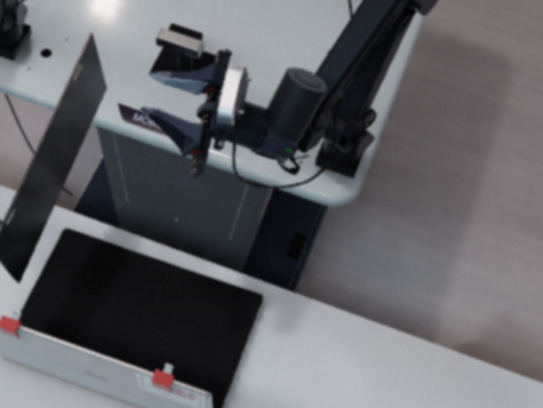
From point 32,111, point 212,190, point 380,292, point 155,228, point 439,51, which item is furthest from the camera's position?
point 439,51

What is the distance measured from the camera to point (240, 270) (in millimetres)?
2346

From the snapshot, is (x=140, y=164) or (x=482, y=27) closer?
(x=140, y=164)

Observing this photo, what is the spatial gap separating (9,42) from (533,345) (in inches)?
54.12

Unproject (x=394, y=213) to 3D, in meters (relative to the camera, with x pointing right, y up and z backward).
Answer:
(0.299, -0.022, -2.629)

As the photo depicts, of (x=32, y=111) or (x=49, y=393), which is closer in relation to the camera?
(x=49, y=393)

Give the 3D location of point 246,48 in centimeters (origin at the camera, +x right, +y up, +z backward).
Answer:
(-4.4, 27.3, -188.6)

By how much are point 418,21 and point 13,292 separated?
0.877m

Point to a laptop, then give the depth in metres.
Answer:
[147, 308], 1.590 metres

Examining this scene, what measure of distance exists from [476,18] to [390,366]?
1.638 meters

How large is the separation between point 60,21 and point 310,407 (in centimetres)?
81.4

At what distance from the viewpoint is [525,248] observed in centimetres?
261.1

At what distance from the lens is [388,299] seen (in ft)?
8.206

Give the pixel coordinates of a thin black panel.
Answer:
[36, 180]

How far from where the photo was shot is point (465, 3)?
302.2cm

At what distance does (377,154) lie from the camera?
2717 mm

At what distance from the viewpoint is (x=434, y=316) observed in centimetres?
248.9

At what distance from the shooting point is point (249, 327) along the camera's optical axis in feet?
5.213

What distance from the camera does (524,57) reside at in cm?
293.5
